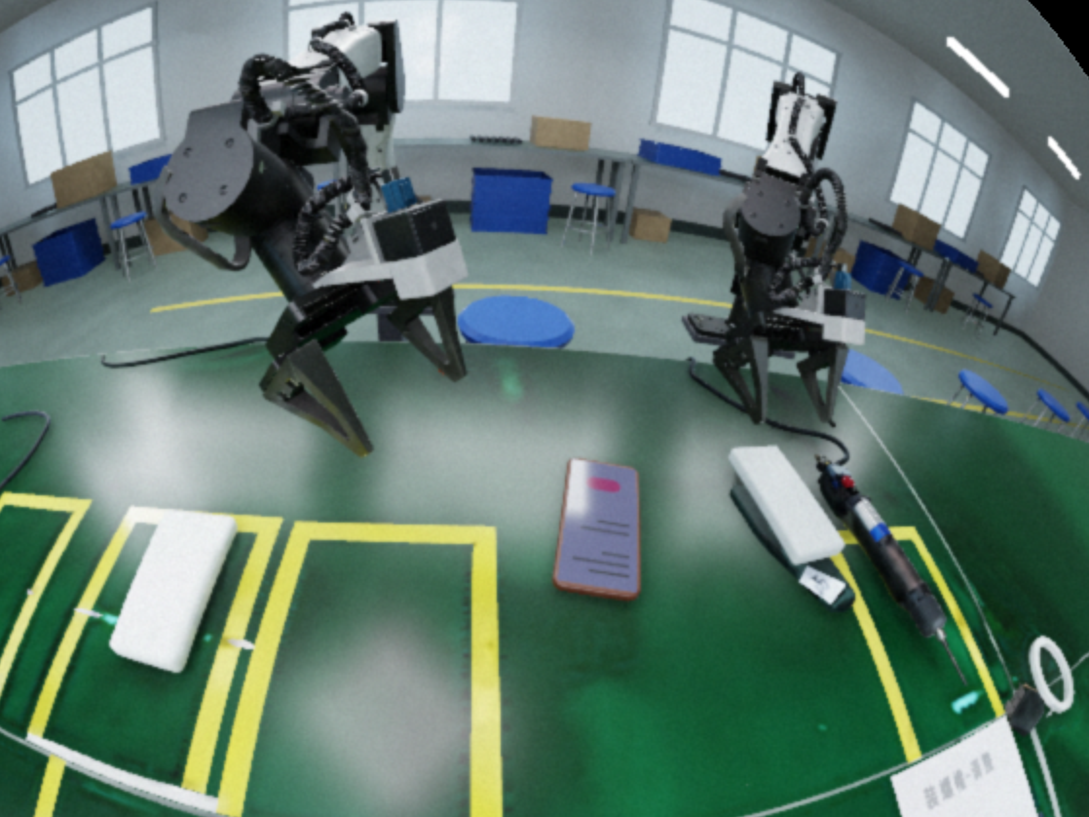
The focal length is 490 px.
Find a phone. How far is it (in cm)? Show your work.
Position in the image: (612, 519)
Opposite edges: (559, 523), (640, 534)
Apparent size = √((640 − 559)² + (534 − 523)²) = 82 px
Real size ≈ 7.4 cm
Depth = focal length × real size / apparent size = 490 × 7.4 / 82 = 44.2 cm
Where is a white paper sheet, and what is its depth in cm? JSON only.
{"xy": [928, 804], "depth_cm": 22.1}
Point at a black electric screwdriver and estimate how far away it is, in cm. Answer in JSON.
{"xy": [906, 593], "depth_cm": 34.3}
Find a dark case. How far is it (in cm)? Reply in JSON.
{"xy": [838, 599], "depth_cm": 37.0}
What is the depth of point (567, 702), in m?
0.314
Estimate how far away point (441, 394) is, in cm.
56.9
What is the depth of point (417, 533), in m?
0.417
